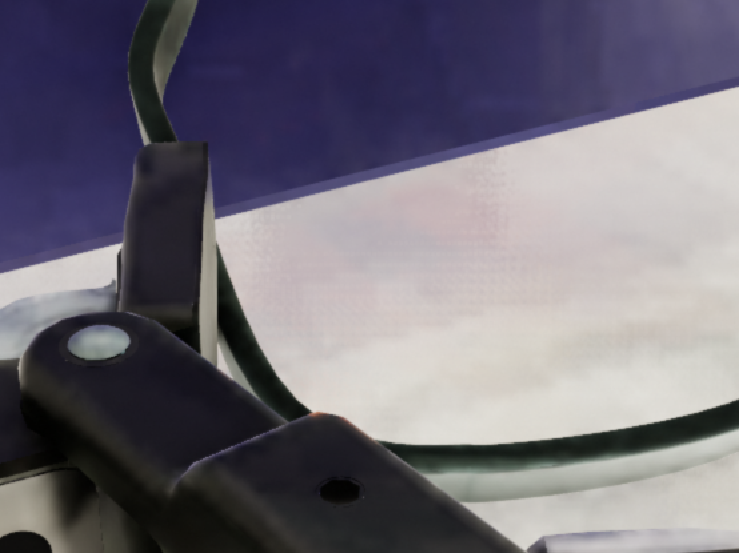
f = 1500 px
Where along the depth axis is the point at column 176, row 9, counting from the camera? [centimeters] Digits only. 17.4
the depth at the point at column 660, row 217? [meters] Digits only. 0.270
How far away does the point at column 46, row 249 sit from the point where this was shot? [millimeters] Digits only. 221
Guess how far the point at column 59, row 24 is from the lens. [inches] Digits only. 9.6
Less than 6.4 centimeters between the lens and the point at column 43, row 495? no
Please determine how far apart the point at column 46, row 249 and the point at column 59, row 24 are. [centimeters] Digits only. 4.3
